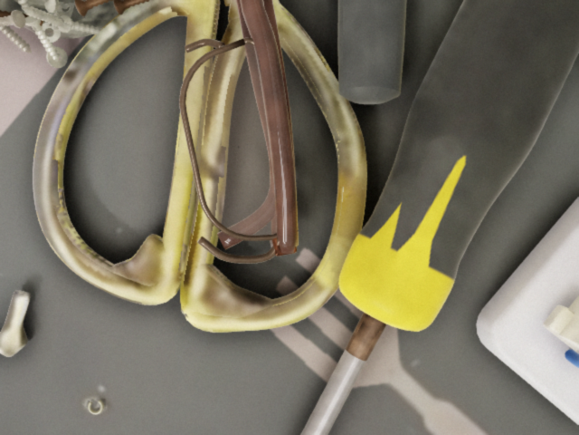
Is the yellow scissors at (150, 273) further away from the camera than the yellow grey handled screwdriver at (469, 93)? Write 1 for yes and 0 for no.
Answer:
1
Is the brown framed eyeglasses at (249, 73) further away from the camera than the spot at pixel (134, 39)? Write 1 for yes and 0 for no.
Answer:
0
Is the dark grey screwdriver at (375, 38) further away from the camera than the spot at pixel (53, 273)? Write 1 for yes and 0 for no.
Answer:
0
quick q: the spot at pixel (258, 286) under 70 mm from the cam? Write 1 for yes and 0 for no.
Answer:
0
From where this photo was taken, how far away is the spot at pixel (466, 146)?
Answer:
147 mm.
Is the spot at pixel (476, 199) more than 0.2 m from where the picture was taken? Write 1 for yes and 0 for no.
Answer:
0
